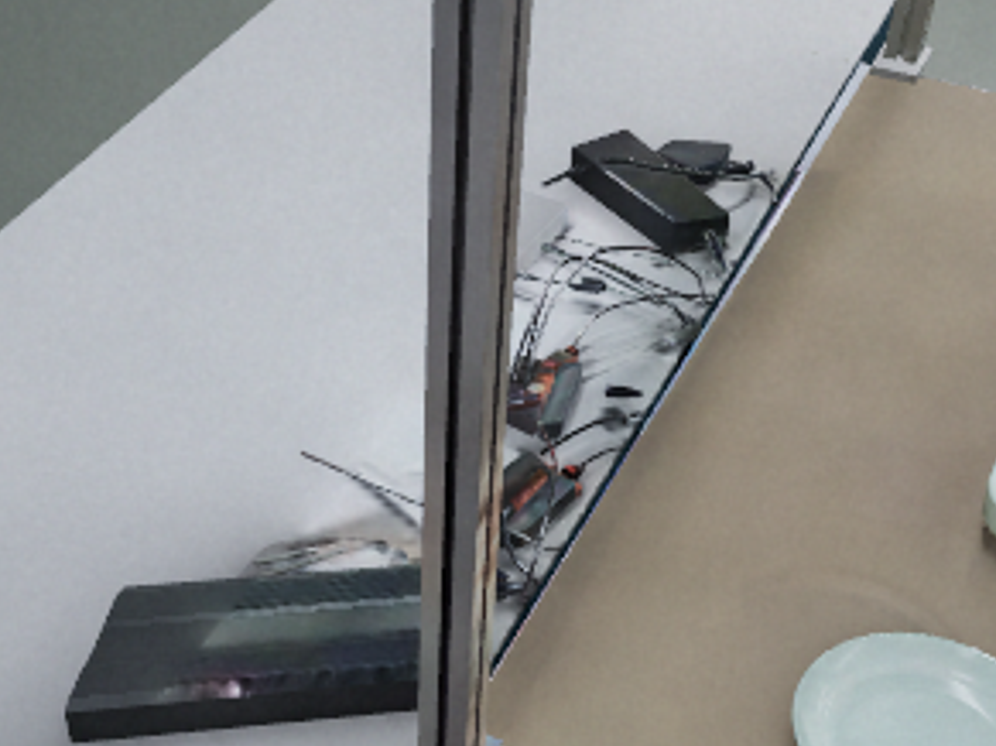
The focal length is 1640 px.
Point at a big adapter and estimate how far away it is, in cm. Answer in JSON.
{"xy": [634, 200], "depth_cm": 176.2}
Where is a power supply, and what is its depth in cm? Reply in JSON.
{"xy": [330, 641], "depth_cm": 130.2}
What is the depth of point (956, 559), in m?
1.386
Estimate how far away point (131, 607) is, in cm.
133.5
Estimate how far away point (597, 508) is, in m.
1.448
